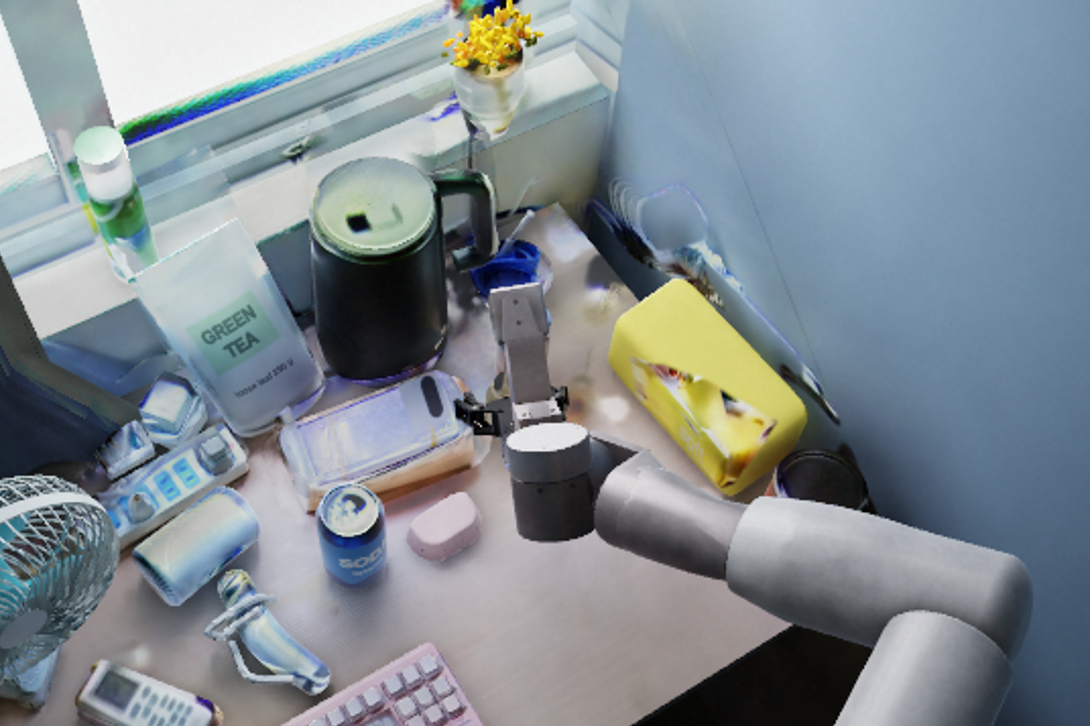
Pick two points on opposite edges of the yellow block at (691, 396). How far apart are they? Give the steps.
Actual size ~ 12.8 cm
Endpoints: (661, 424), (749, 345)
Size in the image = sqrt((749 - 661)**2 + (424 - 345)**2) = 118 px
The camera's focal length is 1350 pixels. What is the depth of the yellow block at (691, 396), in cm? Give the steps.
Depth = focal length * actual size / size in the image = 1350 * 12.8 / 118 = 146.4 cm
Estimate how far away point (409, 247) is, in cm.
129.3
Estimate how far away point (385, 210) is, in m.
1.30
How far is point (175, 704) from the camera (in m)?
1.27
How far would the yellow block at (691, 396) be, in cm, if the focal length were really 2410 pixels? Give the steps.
Depth = focal length * actual size / size in the image = 2410 * 12.8 / 118 = 261.4 cm
